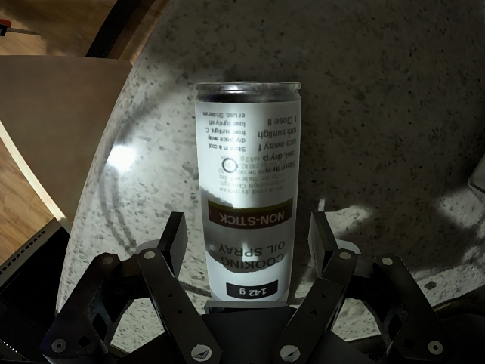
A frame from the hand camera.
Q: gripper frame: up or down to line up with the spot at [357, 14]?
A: It's up in the gripper's frame.
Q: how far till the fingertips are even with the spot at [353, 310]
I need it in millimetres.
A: Roughly 9 millimetres.
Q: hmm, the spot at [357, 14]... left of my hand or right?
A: Right, I think.
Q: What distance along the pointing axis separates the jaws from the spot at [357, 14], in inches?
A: It's 1.0 inches.
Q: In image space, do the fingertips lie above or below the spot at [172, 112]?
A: In the image, the fingertips are below the spot at [172, 112].
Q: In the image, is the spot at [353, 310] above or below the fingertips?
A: The spot at [353, 310] appears below the fingertips in the image.
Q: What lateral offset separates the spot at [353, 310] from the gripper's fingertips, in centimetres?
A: It comes to 9.3 centimetres right.
